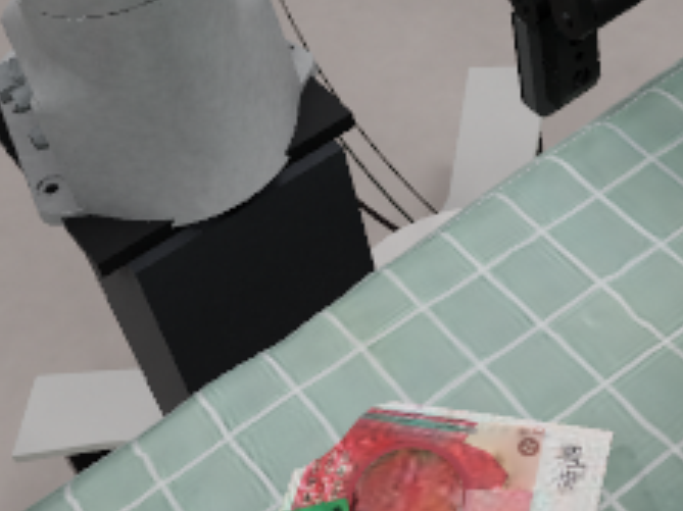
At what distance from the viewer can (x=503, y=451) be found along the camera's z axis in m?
0.670

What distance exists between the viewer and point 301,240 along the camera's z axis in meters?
0.853

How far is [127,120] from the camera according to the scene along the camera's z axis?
75.9cm

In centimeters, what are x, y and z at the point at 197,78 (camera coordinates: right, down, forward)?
(-7.6, -9.3, 75.3)

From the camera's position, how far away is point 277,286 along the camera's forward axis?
0.865 metres

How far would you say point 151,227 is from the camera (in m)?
0.797

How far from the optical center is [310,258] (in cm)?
86.8

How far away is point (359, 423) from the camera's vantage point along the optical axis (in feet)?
2.281

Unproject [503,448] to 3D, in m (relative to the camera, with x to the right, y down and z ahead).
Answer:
(0.076, 0.090, 0.671)

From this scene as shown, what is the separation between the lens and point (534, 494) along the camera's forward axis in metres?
0.652

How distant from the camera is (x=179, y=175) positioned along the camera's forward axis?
0.784 metres

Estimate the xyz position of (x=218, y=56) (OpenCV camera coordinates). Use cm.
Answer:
(-6.5, -10.5, 75.8)
